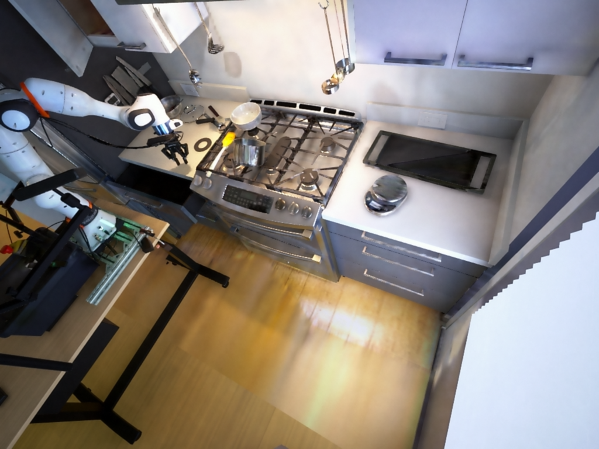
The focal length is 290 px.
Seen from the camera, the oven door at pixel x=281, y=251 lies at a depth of 1.7 meters.
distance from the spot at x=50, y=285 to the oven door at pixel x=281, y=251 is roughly 1.1 meters
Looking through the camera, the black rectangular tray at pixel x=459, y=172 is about 1.2 meters away.
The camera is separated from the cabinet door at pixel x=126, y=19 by 1.3 meters.
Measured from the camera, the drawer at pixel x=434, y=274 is 1.3 meters away.
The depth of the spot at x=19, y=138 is 1.1 meters.
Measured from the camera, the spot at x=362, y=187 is 1.3 meters away.
